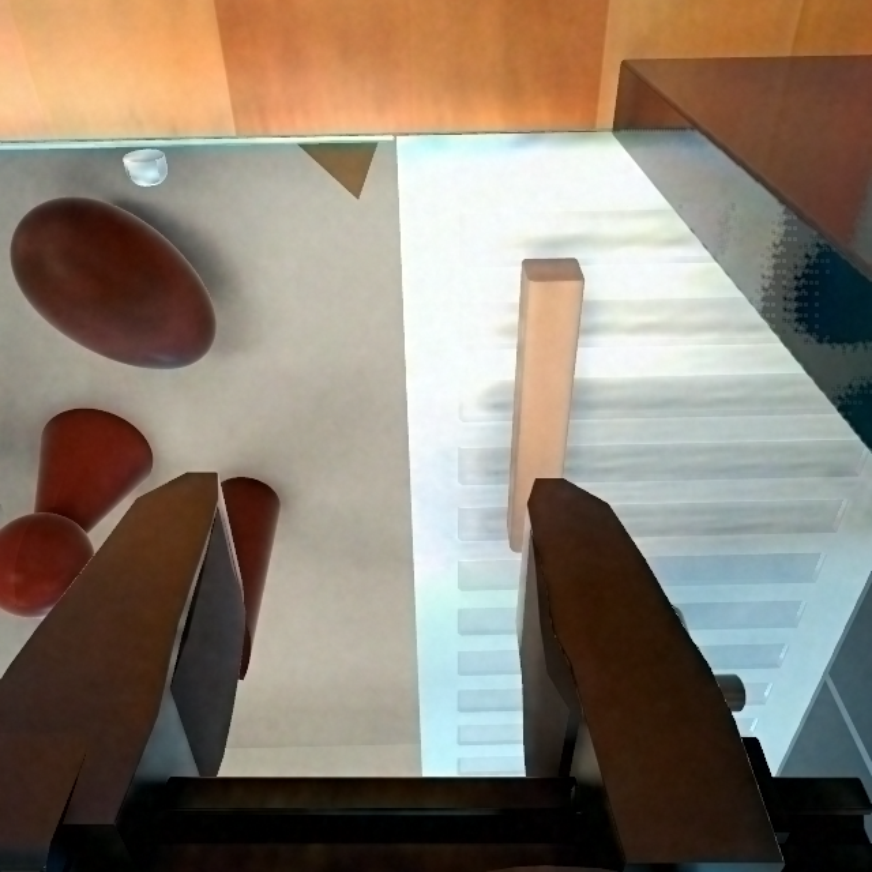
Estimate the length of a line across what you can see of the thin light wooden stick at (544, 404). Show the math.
Physical span ~ 1.1 cm
Edges: (513, 403), (570, 406)
Span in pixels = sqrt((570 - 513)**2 + (406 - 403)**2) = 57 px
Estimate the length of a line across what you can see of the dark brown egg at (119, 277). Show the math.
Physical span ~ 3.9 cm
Edges: (76, 343), (153, 227)
Span in pixels = sqrt((153 - 76)**2 + (343 - 227)**2) = 139 px
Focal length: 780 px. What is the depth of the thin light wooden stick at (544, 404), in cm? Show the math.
Depth = focal length * physical span / span in pixels = 780 * 1.1 / 57 = 15.1 cm
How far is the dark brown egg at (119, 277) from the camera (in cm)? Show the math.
Depth = focal length * physical span / span in pixels = 780 * 3.9 / 139 = 21.9 cm
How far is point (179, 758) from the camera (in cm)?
8.0
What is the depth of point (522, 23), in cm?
12.1
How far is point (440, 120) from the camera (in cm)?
12.9
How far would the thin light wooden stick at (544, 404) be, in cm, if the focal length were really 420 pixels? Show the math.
Depth = focal length * physical span / span in pixels = 420 * 1.1 / 57 = 8.1 cm
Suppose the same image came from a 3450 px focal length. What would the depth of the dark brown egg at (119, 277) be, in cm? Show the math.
Depth = focal length * physical span / span in pixels = 3450 * 3.9 / 139 = 96.8 cm
